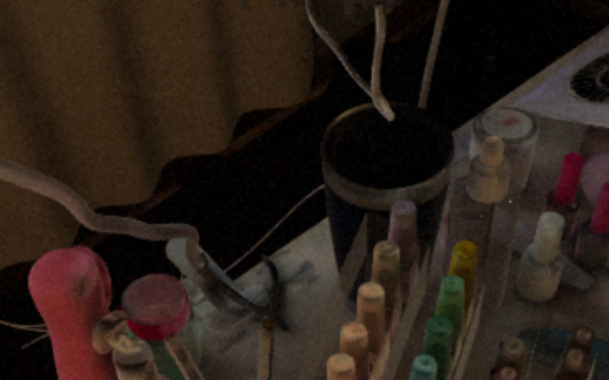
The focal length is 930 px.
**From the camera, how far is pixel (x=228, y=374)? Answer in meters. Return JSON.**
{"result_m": 0.72}

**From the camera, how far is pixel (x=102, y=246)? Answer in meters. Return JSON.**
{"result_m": 1.84}

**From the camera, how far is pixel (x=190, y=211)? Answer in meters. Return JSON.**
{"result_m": 1.90}

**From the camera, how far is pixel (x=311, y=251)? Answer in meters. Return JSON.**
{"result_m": 0.81}

